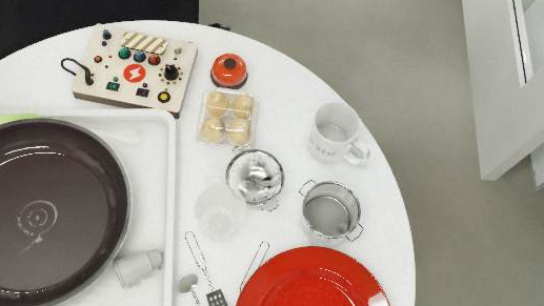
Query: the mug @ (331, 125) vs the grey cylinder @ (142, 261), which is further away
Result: the mug
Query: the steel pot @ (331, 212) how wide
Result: about 100 millimetres
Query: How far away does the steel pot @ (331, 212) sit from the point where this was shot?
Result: about 1068 millimetres
